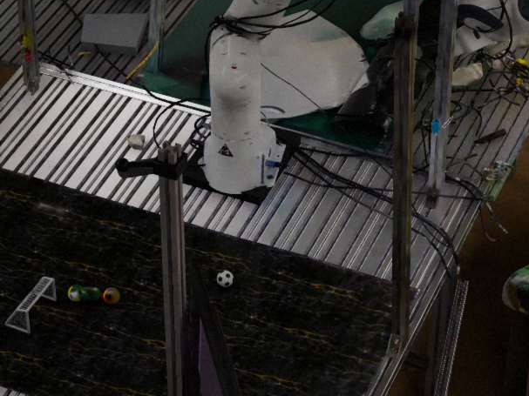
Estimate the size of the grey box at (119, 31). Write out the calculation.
Actual span ≈ 15.4 cm
Opposite edges: (82, 27), (142, 34)
Apparent span = √((142 - 82)² + (34 - 27)²) = 60 px
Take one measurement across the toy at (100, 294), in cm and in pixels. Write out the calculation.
Actual span ≈ 10.9 cm
Opposite edges: (68, 292), (119, 296)
Apparent span = √((119 - 68)² + (296 - 292)²) = 51 px
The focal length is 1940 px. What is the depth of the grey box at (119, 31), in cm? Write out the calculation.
Distance from the camera = focal length · actual span / apparent span = 1940 · 15.4 / 60 = 497.9 cm
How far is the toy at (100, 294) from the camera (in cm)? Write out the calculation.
Distance from the camera = focal length · actual span / apparent span = 1940 · 10.9 / 51 = 414.6 cm
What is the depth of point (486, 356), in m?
5.058
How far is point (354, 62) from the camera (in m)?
4.831
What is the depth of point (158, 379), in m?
3.948
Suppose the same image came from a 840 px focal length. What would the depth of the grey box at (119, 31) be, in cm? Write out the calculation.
Distance from the camera = focal length · actual span / apparent span = 840 · 15.4 / 60 = 215.6 cm
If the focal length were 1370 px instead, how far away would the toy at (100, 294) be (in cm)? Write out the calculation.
Distance from the camera = focal length · actual span / apparent span = 1370 · 10.9 / 51 = 292.8 cm
